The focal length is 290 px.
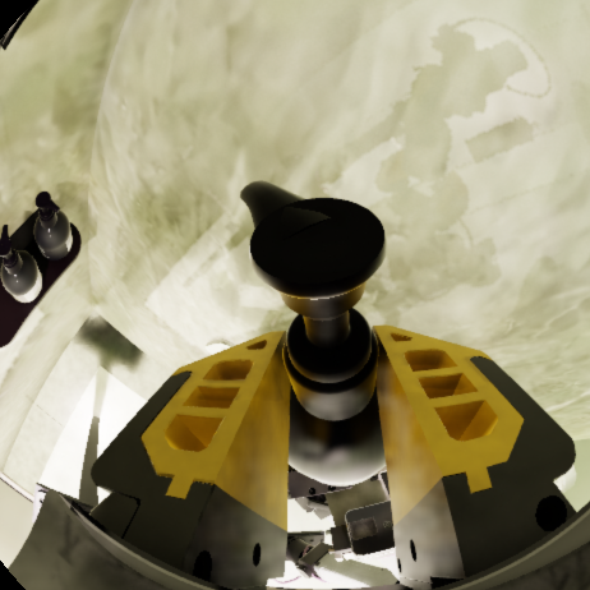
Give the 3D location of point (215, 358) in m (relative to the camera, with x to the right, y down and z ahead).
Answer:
(-0.022, 0.017, 0.077)

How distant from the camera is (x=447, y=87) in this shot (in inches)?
5.81

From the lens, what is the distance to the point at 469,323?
308 mm

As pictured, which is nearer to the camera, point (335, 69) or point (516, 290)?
point (335, 69)

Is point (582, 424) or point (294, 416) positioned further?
point (582, 424)

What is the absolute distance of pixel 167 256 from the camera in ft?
1.671

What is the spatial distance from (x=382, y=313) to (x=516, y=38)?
1.098 feet

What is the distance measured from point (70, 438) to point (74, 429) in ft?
0.194

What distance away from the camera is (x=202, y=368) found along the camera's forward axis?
72 mm

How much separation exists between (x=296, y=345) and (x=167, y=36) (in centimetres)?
32.0

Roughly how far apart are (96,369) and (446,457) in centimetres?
178.6

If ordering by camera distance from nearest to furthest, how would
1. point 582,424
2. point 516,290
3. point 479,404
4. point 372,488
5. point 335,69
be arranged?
1. point 479,404
2. point 335,69
3. point 372,488
4. point 516,290
5. point 582,424

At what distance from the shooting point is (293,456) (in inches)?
4.03

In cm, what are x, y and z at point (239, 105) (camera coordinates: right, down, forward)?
(-5.7, -17.6, 23.1)

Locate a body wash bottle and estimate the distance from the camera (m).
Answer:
(56, 235), 0.345 m

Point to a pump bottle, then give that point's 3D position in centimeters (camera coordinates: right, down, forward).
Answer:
(30, 279), at (-40.1, -2.5, 31.3)

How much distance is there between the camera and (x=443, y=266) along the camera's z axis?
0.877 feet

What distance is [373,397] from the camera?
0.097 meters

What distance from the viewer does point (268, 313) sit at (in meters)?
0.499
